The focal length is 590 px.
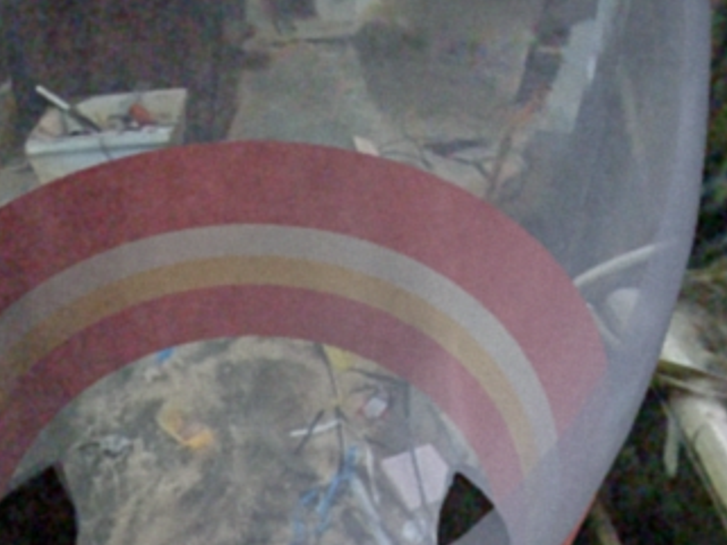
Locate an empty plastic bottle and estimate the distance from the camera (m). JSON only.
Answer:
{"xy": [100, 91], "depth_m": 0.058}

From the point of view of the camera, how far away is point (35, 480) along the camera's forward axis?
0.066 m

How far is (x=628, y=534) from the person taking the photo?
0.543m

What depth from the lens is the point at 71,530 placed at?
0.076m

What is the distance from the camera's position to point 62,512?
2.89 inches

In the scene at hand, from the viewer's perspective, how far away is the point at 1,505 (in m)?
0.057
